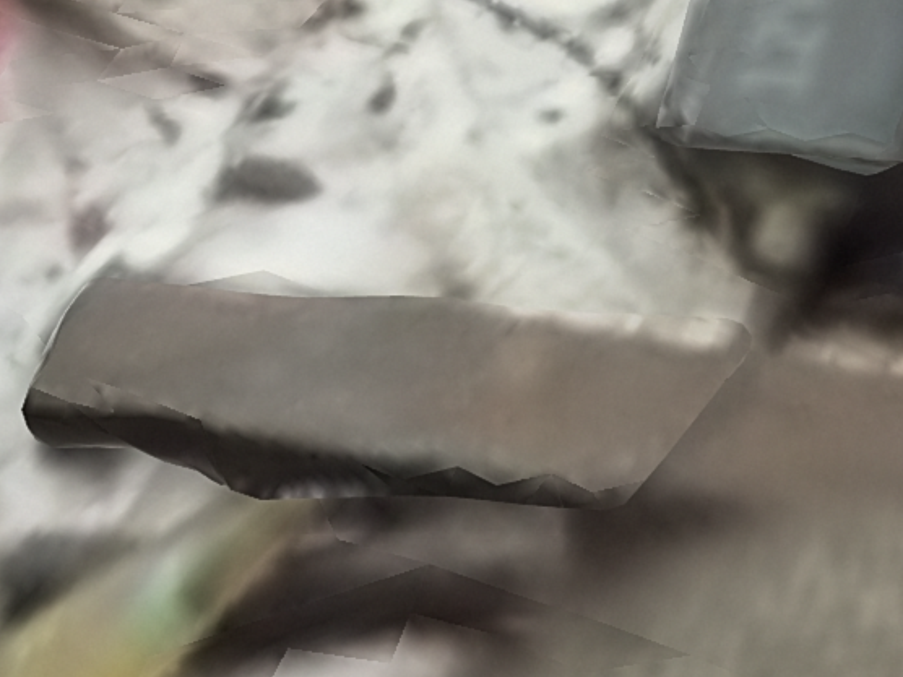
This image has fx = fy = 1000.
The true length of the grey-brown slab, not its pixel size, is 10.5 centimetres.
